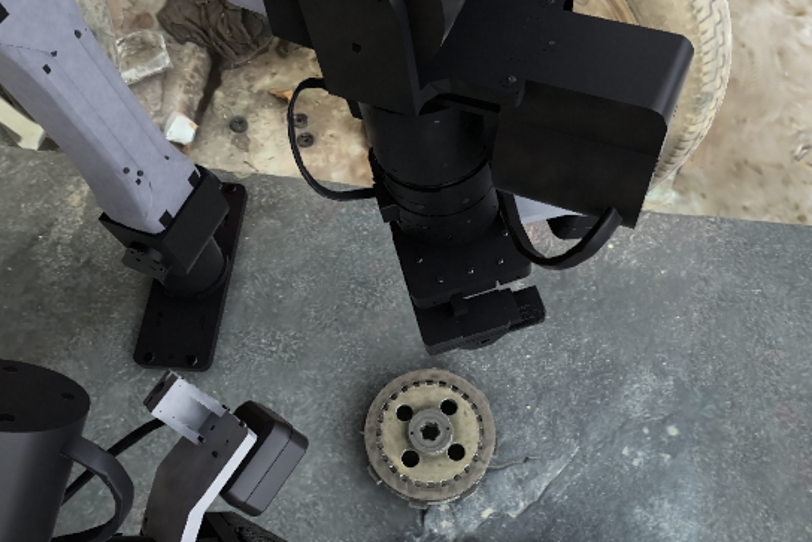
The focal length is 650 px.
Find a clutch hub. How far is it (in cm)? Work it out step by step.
Pixel: (423, 402)
Endpoints: (396, 394), (459, 473)
Size in the image = √((459 − 396)² + (473 − 394)²) = 101 px
Real size ≈ 8.6 cm
Depth = focal length × real size / size in the image = 650 × 8.6 / 101 = 55.3 cm
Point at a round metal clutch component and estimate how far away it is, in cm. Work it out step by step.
Pixel: (429, 375)
Endpoints: (383, 388), (475, 480)
Size in the image = √((475 − 383)² + (480 − 388)²) = 130 px
Real size ≈ 10.9 cm
Depth = focal length × real size / size in the image = 650 × 10.9 / 130 = 54.5 cm
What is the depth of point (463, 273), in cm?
33.2
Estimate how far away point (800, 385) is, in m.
0.599
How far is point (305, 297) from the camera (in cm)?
62.9
